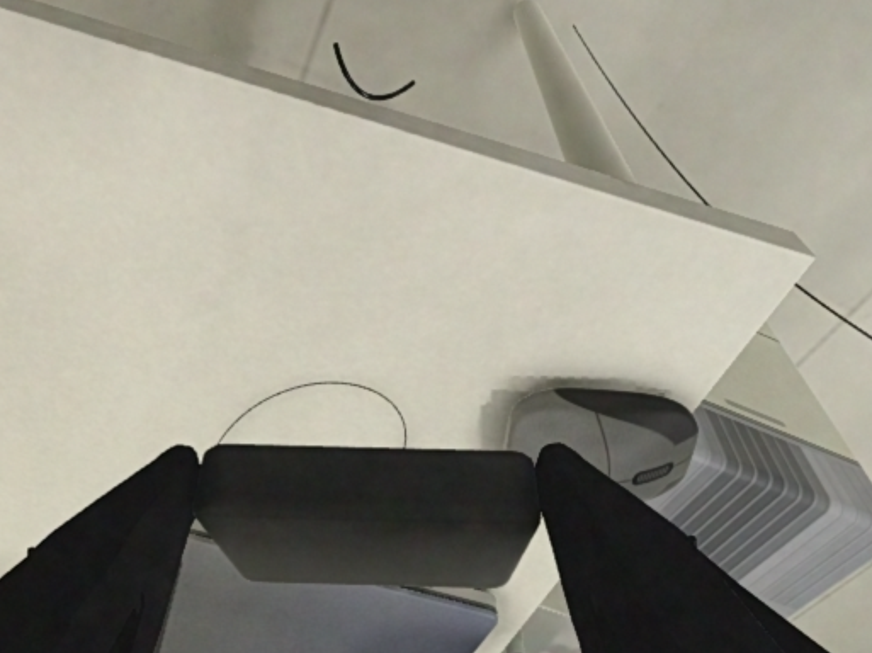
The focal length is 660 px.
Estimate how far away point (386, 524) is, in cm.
10.5
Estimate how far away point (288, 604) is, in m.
0.452
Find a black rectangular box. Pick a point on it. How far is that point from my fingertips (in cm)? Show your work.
Where the fingertips would meet: at (368, 497), depth ≈ 11.2 cm
Black rectangular box: at (388, 529), depth ≈ 10.7 cm
Forward = object depth - fingertip depth = 10.7 - 11.2 = -0.5 cm
Right of the fingertips ≈ 0.3 cm
Down from the fingertips ≈ 0.3 cm
Distance = sqrt(forward^2 + right^2 + down^2) = sqrt((-0.5)^2 + 0.3^2 + 0.3^2) = 0.7 cm
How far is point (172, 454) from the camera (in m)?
0.108
